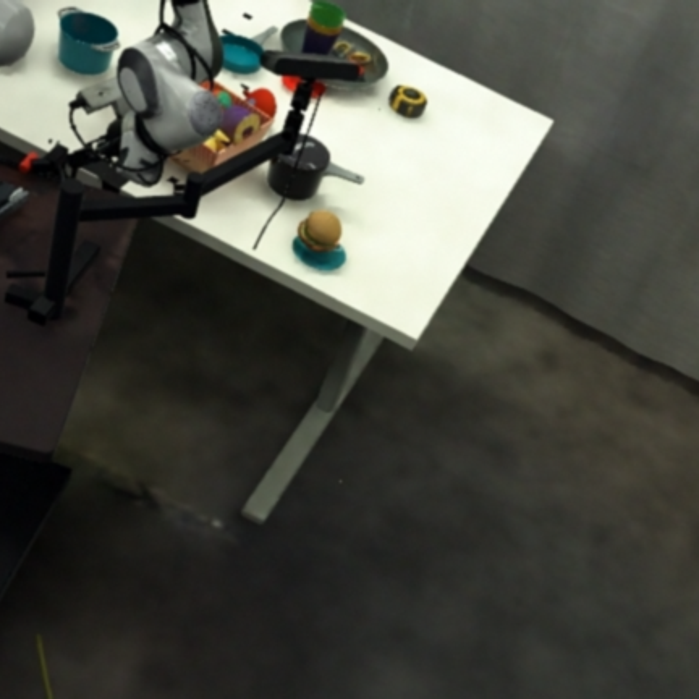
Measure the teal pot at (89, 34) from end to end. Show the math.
Physical span ≈ 11.3 cm
Edge pixels: (58, 41), (117, 41)
Span in pixels = 117 - 58 = 59 px
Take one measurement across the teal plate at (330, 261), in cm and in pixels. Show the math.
Physical span ≈ 10.0 cm
Edge pixels: (293, 250), (345, 259)
Span in pixels = sqrt((345 - 293)^2 + (259 - 250)^2) = 53 px
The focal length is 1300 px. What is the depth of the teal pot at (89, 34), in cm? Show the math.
Depth = focal length * physical span / span in pixels = 1300 * 11.3 / 59 = 249.0 cm
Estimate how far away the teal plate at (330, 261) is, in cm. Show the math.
Depth = focal length * physical span / span in pixels = 1300 * 10.0 / 53 = 245.3 cm
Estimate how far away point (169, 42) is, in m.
2.00
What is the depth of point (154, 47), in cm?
198.2
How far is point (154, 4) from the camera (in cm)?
283.5
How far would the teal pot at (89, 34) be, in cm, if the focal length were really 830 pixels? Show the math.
Depth = focal length * physical span / span in pixels = 830 * 11.3 / 59 = 159.0 cm
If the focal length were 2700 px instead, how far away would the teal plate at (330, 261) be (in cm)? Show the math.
Depth = focal length * physical span / span in pixels = 2700 * 10.0 / 53 = 509.4 cm
